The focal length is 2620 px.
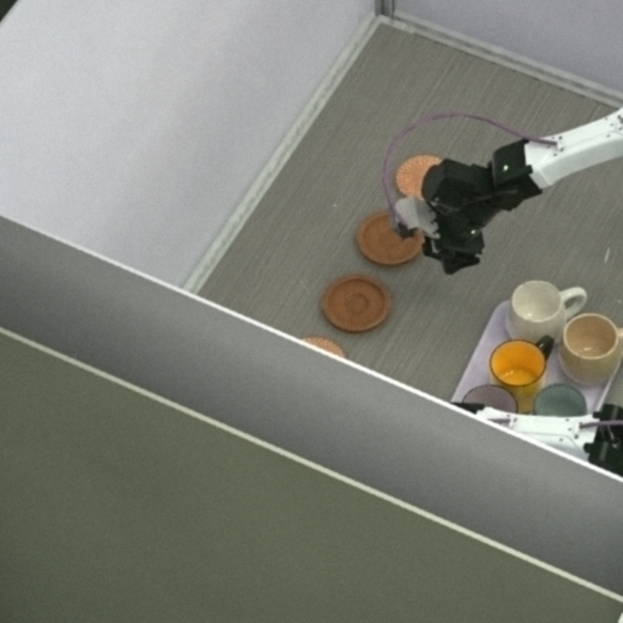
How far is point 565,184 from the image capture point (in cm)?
431.4

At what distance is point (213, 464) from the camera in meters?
3.072

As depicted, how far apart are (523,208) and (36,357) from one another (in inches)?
54.96

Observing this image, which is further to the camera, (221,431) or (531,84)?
(531,84)

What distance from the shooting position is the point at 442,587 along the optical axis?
9.918 ft

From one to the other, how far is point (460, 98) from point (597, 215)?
0.334 metres

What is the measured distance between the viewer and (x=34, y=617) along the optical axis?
12.280 feet

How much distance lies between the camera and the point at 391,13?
4.586m

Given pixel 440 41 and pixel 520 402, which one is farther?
pixel 440 41

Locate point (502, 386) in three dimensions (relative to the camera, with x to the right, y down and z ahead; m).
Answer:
(0.292, 0.114, 4.004)

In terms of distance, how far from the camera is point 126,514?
330.7 cm

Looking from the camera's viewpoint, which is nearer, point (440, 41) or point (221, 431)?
point (221, 431)

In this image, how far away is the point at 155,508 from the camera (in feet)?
10.658

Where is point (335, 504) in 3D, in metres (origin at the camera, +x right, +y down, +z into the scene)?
(0.027, 0.221, 2.997)

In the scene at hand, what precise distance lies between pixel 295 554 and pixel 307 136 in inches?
54.35

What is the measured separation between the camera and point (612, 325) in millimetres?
4042

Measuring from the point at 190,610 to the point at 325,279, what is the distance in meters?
0.922
